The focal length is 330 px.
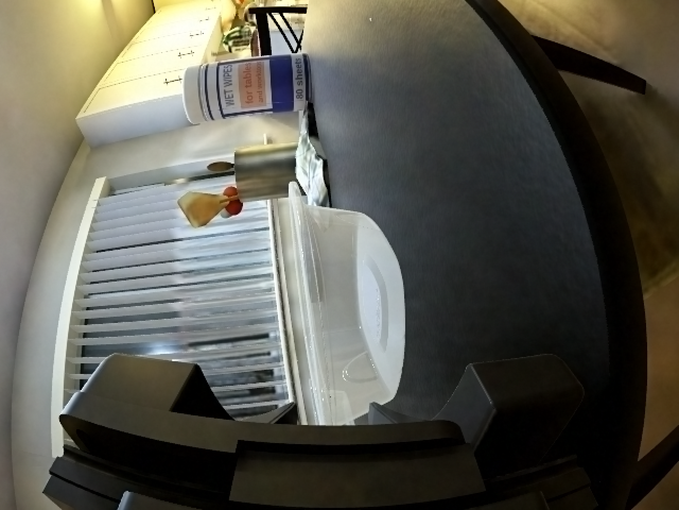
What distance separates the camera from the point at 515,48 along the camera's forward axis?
6.6 centimetres

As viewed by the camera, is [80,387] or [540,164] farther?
[80,387]

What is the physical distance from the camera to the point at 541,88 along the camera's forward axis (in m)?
0.06

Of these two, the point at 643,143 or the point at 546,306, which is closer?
the point at 546,306

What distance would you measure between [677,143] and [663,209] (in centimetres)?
15.9

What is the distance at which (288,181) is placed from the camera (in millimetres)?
700

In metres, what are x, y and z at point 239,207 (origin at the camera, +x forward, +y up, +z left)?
(0.746, 0.112, 0.239)

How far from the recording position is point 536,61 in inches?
2.59

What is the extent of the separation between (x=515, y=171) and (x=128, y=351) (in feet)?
5.72

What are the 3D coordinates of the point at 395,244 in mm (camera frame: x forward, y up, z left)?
(186, 6, -32)

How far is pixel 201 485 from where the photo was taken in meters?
0.03

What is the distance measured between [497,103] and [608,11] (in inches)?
37.46

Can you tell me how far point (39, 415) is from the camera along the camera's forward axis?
0.97 meters

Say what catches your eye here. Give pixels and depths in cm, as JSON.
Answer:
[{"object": "white checked cloth", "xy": [318, 189], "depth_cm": 41.4}, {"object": "brown wooden spatula", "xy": [203, 215], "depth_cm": 70.5}, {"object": "clear lunchbox", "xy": [359, 254], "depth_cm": 17.2}, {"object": "black chair", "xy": [264, 34], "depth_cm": 111.0}]

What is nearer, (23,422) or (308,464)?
(308,464)

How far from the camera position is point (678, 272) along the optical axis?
1.484ft

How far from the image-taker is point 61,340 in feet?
3.83

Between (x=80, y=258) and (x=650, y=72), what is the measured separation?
2418 mm
